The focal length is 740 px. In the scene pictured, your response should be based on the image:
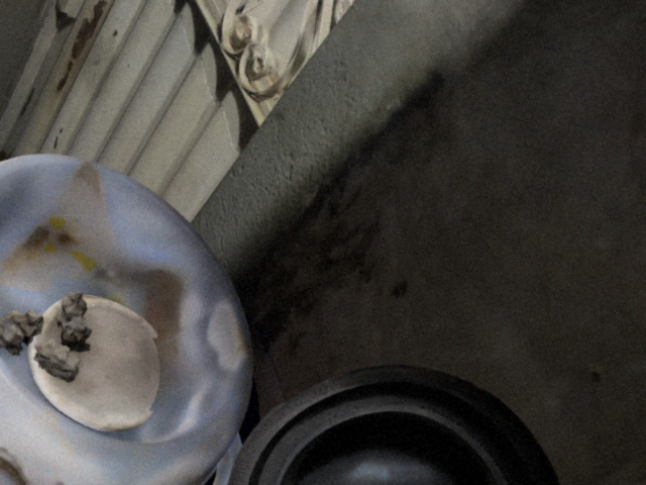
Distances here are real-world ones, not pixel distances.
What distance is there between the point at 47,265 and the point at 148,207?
70 mm

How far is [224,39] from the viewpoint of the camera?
0.858 metres

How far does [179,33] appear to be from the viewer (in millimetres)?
1001

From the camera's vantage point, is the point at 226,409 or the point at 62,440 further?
the point at 226,409

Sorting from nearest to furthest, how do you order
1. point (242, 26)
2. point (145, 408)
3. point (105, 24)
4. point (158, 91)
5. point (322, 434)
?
1. point (322, 434)
2. point (145, 408)
3. point (242, 26)
4. point (158, 91)
5. point (105, 24)

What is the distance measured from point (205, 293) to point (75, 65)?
951 mm

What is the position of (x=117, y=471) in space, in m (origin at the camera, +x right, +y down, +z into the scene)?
(-0.092, 0.103, 0.332)

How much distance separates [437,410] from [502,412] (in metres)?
0.019

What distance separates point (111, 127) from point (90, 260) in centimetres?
72.6

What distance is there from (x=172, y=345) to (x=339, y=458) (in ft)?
0.814

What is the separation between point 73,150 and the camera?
122.5cm

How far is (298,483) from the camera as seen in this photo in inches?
9.12

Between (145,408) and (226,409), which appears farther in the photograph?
(145,408)

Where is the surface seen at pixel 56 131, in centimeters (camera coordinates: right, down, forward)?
(-46.6, -19.3, 128.7)

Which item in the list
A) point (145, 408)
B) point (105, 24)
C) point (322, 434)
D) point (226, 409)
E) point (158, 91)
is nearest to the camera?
point (322, 434)

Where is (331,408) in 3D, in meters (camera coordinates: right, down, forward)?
(0.003, 0.050, 0.223)

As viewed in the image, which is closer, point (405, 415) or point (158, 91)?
point (405, 415)

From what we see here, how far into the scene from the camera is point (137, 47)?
43.08 inches

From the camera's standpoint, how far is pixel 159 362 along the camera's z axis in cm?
45.6

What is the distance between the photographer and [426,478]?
0.754 feet

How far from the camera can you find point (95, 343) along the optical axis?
0.434 m

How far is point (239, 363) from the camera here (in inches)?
16.47

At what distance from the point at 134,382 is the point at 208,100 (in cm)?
58.2
